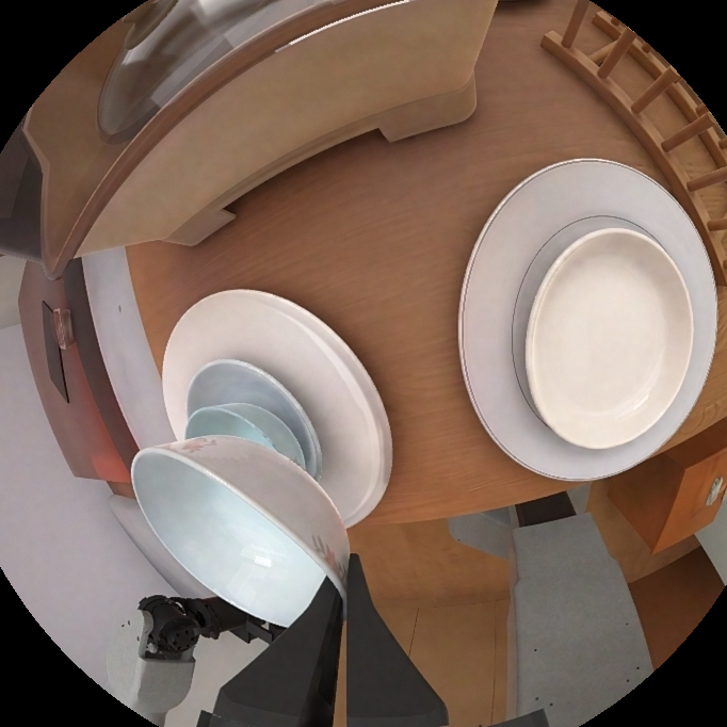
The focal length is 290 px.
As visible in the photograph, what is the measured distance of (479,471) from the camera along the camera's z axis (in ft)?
0.762

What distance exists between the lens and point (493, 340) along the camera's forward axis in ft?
0.589

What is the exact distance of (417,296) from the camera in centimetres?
20.6

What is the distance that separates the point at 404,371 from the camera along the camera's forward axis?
22.5cm

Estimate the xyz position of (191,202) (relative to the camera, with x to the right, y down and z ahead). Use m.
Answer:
(-0.126, -0.117, 0.163)

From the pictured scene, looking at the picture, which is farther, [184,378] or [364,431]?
[184,378]

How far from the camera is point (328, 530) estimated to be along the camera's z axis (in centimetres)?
9.1

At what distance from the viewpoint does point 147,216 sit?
0.472 ft

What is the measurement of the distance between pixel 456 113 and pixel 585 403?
0.230 m

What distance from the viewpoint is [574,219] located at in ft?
0.472

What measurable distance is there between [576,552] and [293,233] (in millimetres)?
587

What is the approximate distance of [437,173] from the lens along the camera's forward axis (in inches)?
6.89

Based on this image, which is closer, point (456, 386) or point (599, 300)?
point (599, 300)

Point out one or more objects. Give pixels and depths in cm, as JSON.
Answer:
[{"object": "light blue bowl", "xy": [277, 552], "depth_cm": 14.3}, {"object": "white dish", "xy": [620, 345], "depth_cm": 15.3}]

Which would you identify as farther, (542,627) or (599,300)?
(542,627)

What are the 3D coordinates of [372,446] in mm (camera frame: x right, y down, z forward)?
(7, 65, 222)

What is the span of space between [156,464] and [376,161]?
0.239m

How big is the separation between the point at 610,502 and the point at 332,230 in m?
1.704
